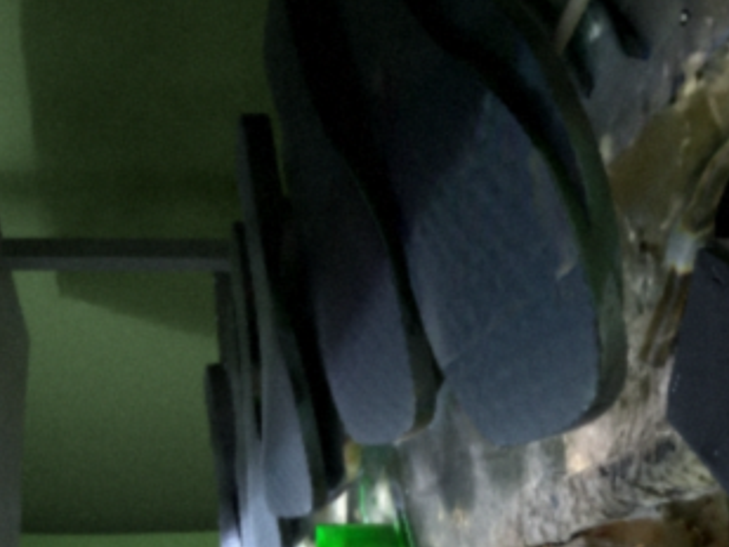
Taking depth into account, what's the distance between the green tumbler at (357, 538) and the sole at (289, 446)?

64.8cm

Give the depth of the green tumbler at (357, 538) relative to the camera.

92.4cm

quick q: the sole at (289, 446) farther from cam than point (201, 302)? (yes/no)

No

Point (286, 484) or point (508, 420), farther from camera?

Point (286, 484)

